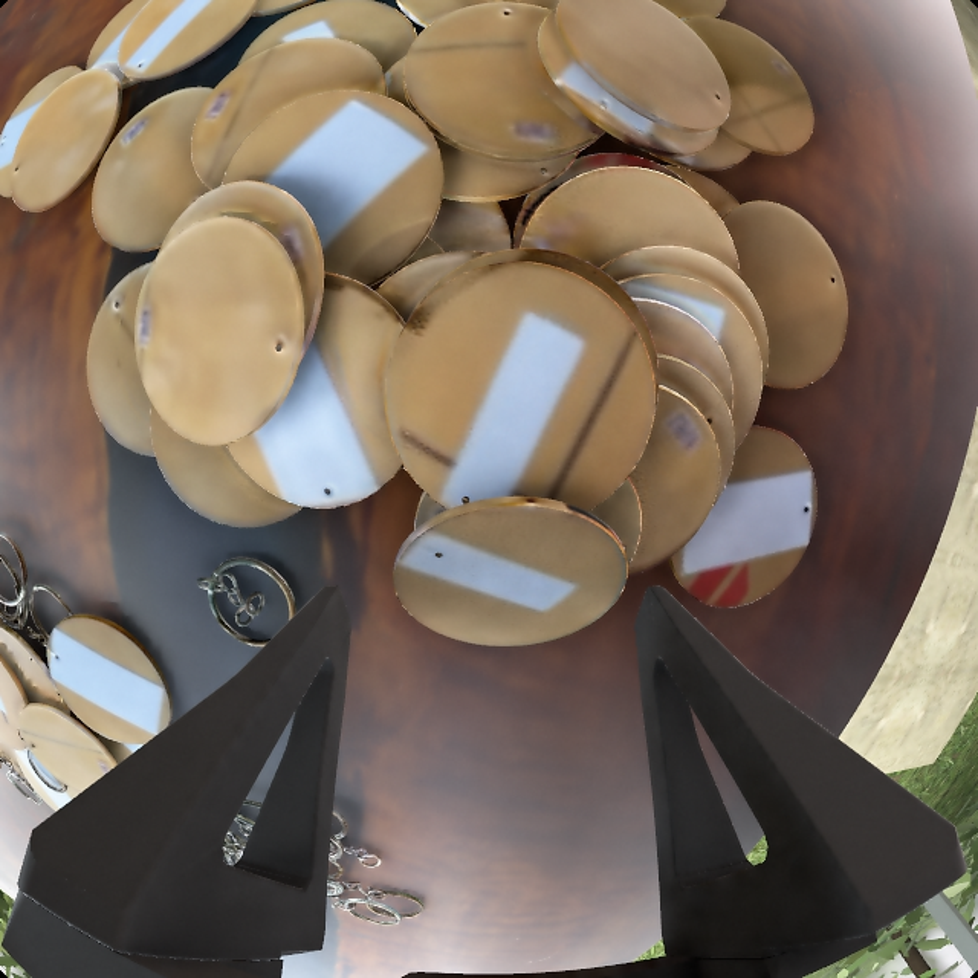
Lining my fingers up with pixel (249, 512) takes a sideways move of 58 mm left.
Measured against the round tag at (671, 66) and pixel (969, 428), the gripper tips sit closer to the round tag at (671, 66).
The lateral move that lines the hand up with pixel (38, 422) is 139 mm left.
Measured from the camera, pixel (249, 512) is 103 mm away.
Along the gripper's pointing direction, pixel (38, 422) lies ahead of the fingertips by 27 mm.
